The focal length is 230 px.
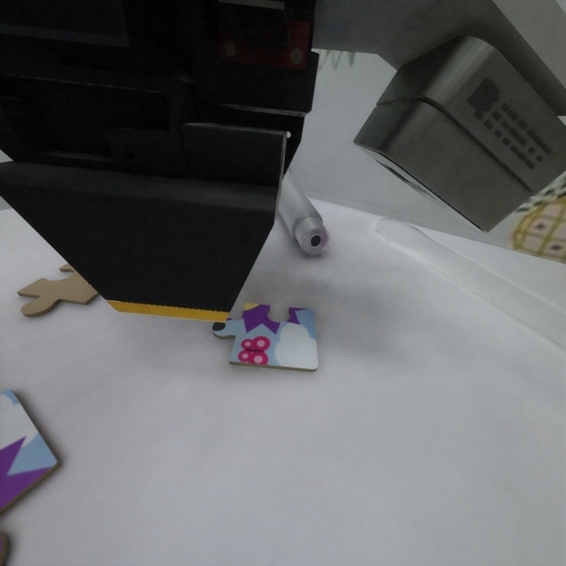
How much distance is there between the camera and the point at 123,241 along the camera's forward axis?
5.3cm

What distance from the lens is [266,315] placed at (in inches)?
5.29

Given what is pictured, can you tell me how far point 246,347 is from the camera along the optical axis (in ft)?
0.38

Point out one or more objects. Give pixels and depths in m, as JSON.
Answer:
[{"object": "silver tapered cylinder", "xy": [308, 233], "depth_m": 0.187}]

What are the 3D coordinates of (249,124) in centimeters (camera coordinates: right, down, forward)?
(-1.3, -6.2, 9.0)

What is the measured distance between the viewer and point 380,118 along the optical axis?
0.07m

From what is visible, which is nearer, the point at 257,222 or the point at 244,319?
the point at 257,222

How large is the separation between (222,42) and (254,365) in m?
0.11

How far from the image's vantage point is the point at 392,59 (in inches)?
3.02

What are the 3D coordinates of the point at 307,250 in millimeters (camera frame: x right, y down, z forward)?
(21, -28, 197)

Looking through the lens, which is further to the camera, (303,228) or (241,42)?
(303,228)

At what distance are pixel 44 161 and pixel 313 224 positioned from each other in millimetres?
160

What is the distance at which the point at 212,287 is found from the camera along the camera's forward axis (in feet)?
0.20

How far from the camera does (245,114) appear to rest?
8.8 cm

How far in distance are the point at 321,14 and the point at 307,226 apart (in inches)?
5.32

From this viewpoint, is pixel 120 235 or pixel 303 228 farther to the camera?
pixel 303 228

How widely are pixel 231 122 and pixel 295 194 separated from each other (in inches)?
5.86

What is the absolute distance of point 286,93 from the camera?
0.04 m
